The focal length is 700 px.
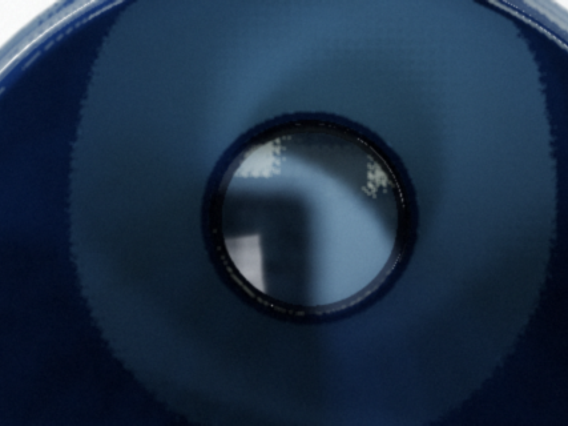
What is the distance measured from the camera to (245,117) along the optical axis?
0.14 m

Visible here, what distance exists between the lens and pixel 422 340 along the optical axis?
13.8cm

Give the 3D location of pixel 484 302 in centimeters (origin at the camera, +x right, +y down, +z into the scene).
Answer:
(3.5, 1.6, 12.4)

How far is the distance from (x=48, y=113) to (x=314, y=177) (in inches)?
3.46

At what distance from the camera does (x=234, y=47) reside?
0.10 meters

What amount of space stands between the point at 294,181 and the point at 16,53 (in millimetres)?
99

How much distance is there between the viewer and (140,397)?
117 mm

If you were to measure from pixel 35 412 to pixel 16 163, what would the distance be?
0.114ft

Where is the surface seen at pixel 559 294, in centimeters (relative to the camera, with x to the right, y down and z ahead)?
(3.9, 1.2, 10.0)

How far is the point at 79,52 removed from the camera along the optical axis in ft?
0.23

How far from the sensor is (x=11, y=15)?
0.606ft

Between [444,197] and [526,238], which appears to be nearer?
[526,238]

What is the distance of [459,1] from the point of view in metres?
0.07

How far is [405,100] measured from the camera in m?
0.12

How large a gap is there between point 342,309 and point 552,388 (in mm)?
71

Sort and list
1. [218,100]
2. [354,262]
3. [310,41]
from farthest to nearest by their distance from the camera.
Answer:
[354,262] > [218,100] > [310,41]

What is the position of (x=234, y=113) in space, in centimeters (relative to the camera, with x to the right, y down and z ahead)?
(-0.9, -1.9, 13.6)

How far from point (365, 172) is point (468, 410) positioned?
63 millimetres

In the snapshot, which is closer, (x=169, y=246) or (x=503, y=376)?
(x=503, y=376)

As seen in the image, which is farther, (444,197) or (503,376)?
(444,197)

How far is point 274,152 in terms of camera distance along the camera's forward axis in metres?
0.16

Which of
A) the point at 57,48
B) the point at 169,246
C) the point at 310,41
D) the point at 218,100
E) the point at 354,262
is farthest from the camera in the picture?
the point at 354,262
